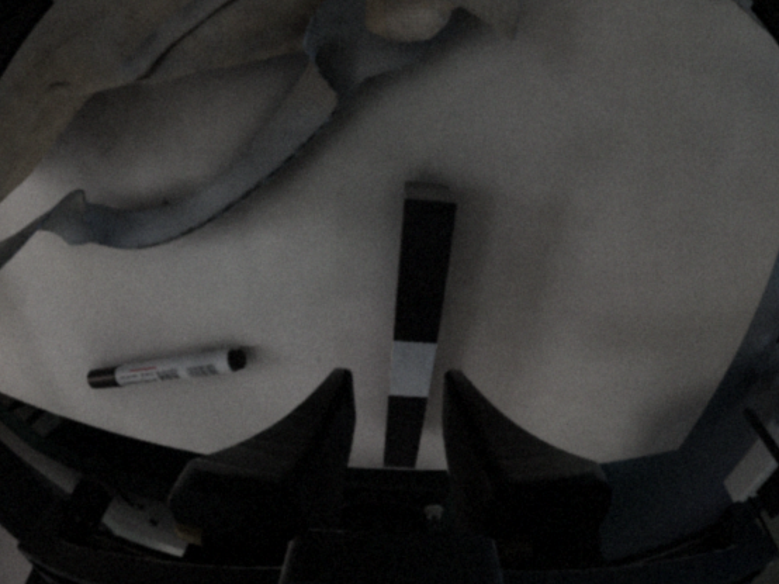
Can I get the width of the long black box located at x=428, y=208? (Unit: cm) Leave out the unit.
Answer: 1.8
